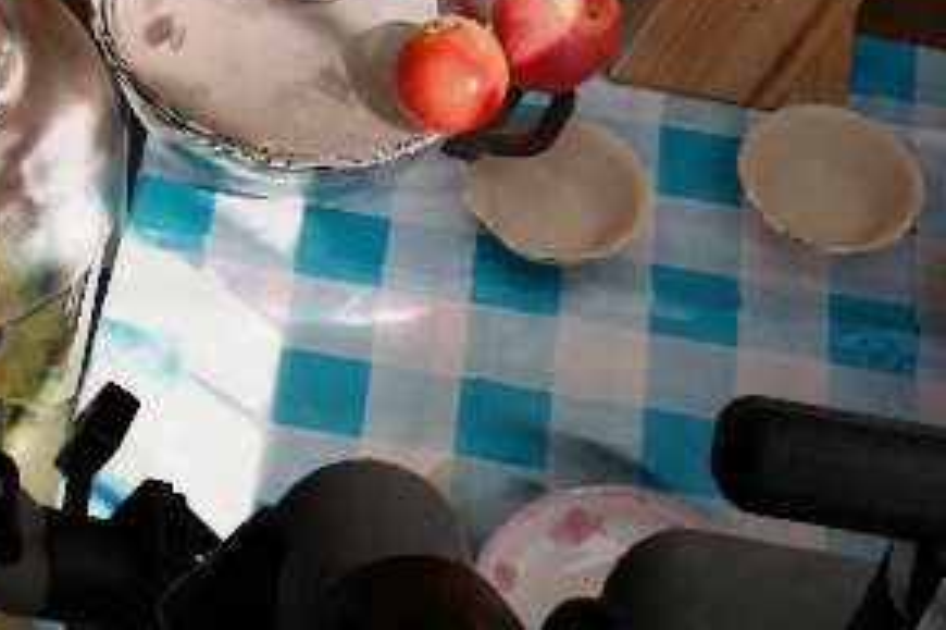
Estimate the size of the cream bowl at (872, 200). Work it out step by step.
Real span ≈ 11.4 cm
Opposite edges: (741, 179), (923, 179)
Span in pixels = 923 − 741 = 182 px
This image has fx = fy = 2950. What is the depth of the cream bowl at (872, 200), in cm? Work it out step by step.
Depth = focal length × real span ÷ span in pixels = 2950 × 11.4 ÷ 182 = 184.8 cm
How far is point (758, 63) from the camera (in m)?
1.873
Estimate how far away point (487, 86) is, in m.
1.733
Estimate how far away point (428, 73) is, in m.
1.727
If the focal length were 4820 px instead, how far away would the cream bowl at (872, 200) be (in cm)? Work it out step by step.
Depth = focal length × real span ÷ span in pixels = 4820 × 11.4 ÷ 182 = 301.9 cm
